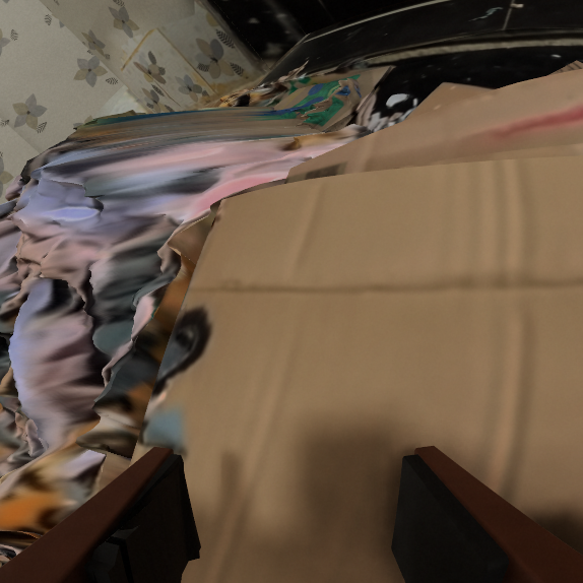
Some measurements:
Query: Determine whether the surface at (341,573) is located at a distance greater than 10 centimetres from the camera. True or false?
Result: false
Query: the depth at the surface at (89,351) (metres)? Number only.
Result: 0.174
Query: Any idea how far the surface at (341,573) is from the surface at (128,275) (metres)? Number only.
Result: 0.173
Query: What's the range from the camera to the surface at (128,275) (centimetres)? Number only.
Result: 18.0
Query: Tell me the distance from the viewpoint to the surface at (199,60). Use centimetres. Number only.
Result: 62.8
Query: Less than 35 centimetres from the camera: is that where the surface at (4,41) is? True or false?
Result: false
